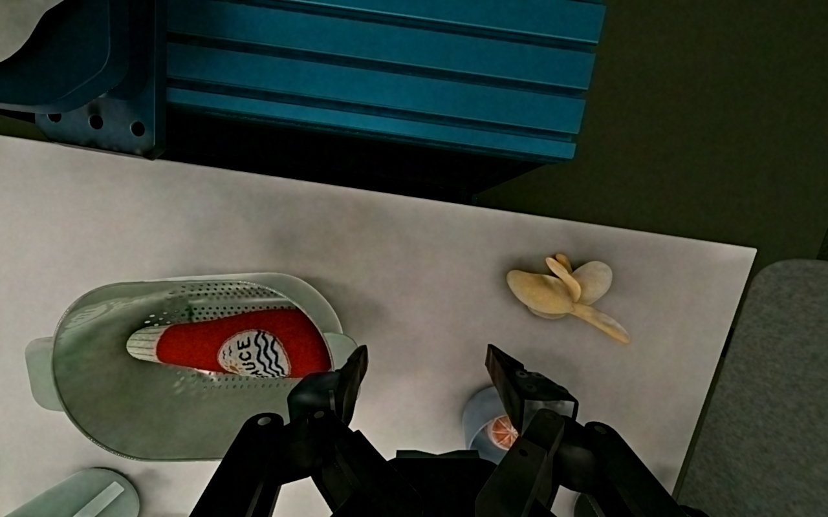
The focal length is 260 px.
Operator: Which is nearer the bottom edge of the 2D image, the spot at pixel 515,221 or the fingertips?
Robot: the fingertips
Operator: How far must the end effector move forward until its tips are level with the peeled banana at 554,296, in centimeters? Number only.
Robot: 7.7
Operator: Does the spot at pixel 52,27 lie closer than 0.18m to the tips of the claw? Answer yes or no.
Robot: no
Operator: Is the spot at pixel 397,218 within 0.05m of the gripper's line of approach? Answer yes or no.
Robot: no
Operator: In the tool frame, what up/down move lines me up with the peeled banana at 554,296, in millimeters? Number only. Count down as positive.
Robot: -18
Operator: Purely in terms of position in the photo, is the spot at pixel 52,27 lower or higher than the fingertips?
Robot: higher
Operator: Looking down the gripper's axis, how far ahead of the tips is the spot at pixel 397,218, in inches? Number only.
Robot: 4.7
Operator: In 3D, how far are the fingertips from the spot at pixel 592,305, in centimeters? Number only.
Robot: 24.1
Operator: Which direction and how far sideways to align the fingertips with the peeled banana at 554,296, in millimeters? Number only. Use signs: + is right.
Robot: 140
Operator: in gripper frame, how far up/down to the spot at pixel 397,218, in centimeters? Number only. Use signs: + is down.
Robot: -10.2
